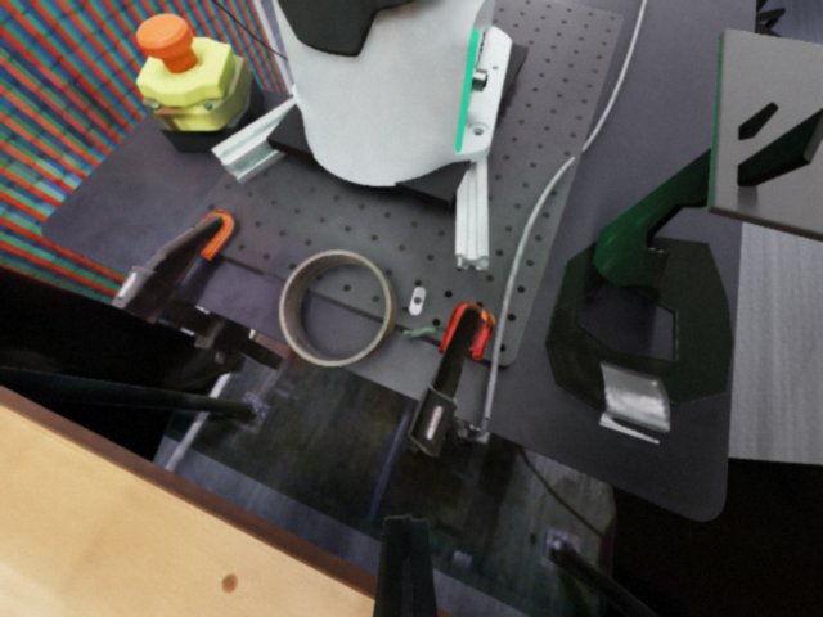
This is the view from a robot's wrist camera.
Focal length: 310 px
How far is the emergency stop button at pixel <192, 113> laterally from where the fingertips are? 7.7 inches left.
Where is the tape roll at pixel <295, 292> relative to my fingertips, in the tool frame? 3.4 inches left; 1.7 inches up; 6.4 inches forward.
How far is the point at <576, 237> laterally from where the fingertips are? 5.8 inches right.
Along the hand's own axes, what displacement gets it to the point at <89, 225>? 12.0 inches left; 3.7 inches up; 9.2 inches forward.
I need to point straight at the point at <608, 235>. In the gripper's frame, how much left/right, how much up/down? 6.1 inches right; 3.3 inches up.
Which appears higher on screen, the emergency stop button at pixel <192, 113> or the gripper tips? The emergency stop button at pixel <192, 113>.
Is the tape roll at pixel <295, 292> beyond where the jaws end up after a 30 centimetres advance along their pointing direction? No.
